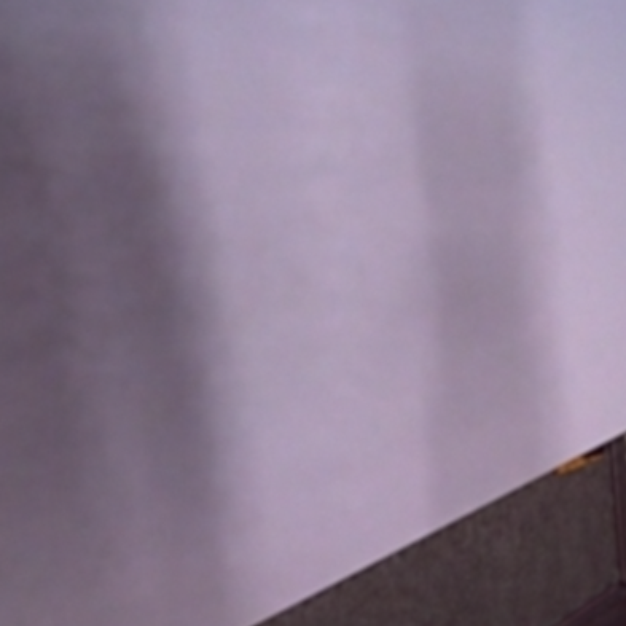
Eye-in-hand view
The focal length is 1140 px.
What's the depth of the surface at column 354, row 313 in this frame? Roughly 9.0 inches.
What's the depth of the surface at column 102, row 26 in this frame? Roughly 7.3 inches.
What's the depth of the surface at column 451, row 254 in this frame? Roughly 9.8 inches.
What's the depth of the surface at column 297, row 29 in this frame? Roughly 8.4 inches.
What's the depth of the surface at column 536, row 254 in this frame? Roughly 10.6 inches.
